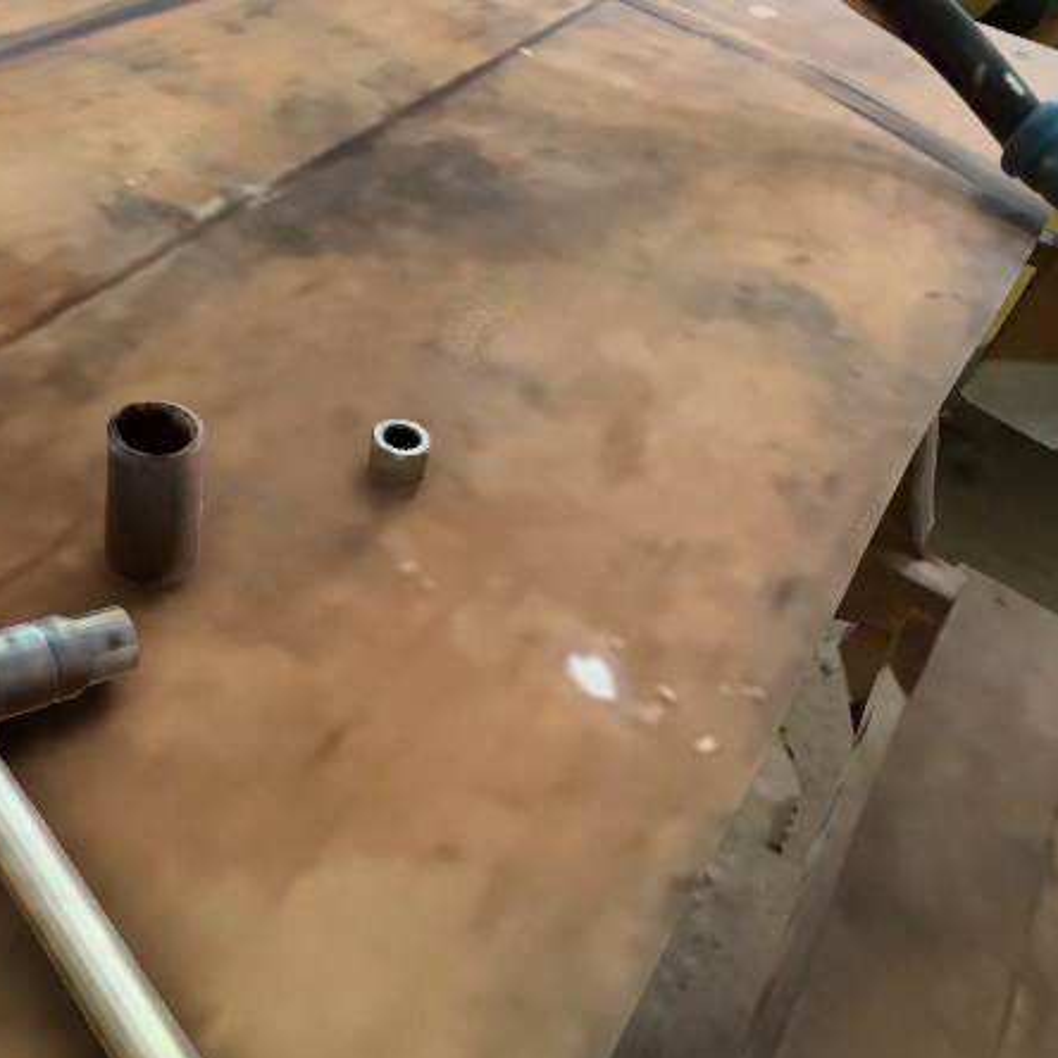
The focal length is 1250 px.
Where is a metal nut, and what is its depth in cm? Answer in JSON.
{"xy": [401, 470], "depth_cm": 32.1}
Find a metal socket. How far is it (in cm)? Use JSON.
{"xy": [158, 489], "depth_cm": 26.6}
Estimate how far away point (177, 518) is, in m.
0.28
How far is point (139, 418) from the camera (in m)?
0.28
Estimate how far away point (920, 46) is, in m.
0.50
